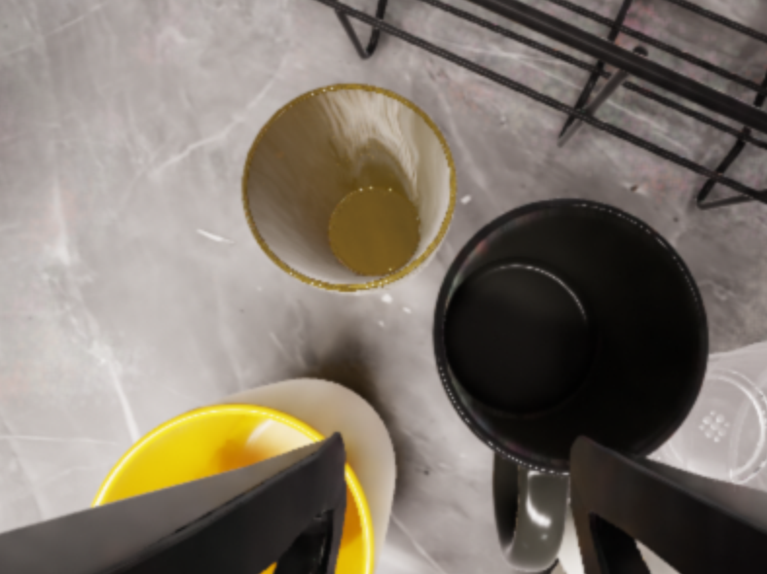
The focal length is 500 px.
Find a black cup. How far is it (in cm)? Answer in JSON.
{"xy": [583, 279], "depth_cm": 22.6}
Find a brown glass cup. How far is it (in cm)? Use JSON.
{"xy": [337, 216], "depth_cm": 24.7}
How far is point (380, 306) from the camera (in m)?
0.246
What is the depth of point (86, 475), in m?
0.233
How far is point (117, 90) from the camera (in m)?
0.257
